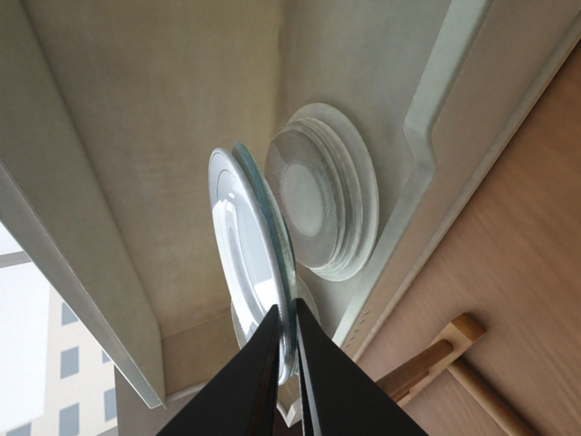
Range to the wooden plate rack @ [411, 378], in m? Return JSON.
Answer:
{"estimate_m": 0.143}
distance from the wooden plate rack @ [411, 378] to the spot at [481, 176], in m? Return JSON.
Answer:
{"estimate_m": 0.130}
Check whether the distance from the camera to the spot at [481, 176] is below 0.06 m. Return JSON.
Answer:
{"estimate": false}
Distance of the spot at [60, 195] from the lens, in m? Return JSON.
Answer:
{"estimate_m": 0.178}
